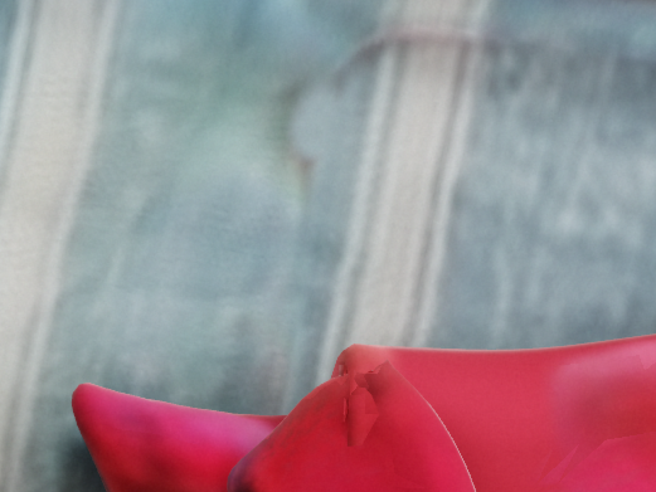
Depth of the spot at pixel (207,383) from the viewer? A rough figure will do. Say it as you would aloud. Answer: twelve inches
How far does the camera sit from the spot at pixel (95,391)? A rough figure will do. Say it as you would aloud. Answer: eleven inches
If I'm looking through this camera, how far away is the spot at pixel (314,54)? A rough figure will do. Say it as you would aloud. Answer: eleven inches
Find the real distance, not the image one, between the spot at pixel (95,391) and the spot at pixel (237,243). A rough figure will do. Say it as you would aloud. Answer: two inches
